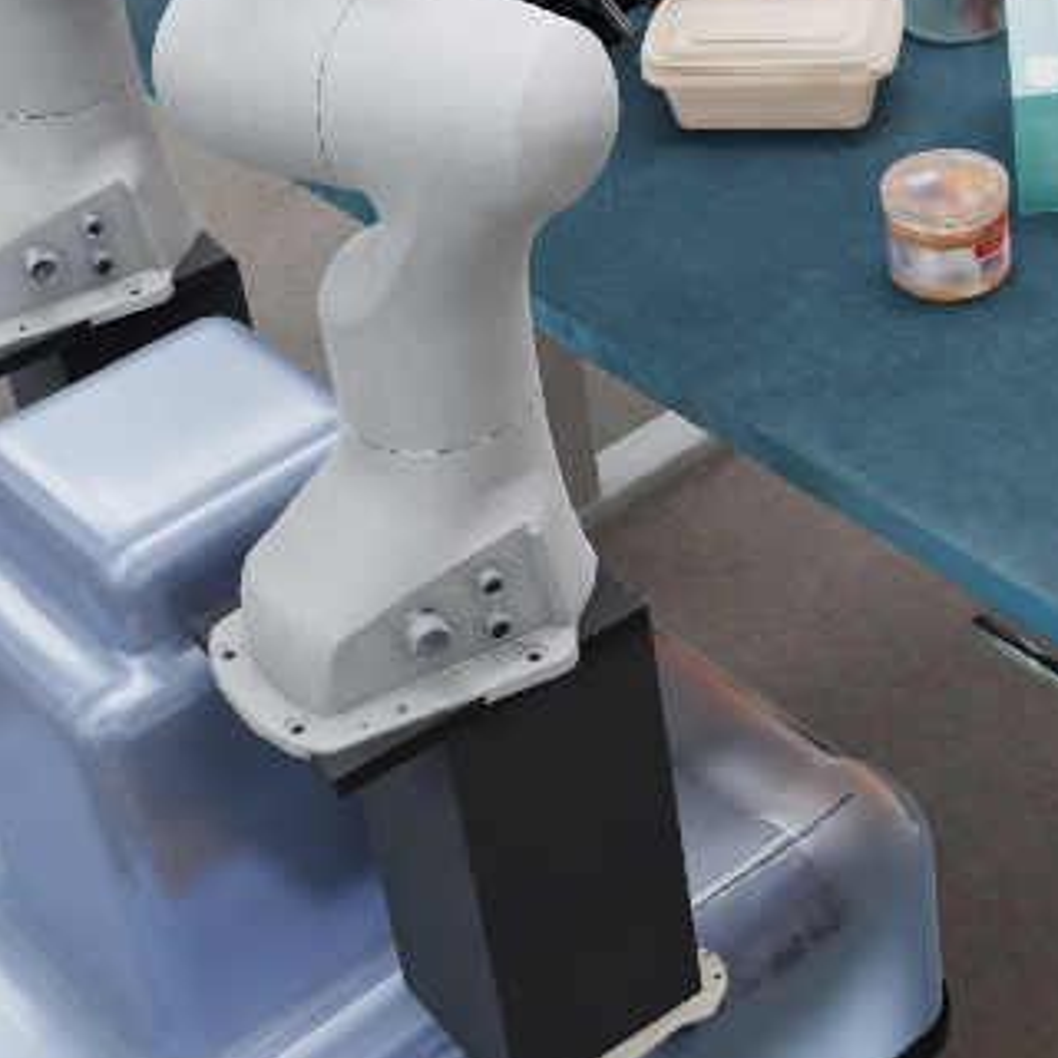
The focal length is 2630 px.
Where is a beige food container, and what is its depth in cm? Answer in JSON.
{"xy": [722, 97], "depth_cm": 190.7}
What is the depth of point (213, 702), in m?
1.57
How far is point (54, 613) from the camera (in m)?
1.60
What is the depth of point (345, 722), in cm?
141.2
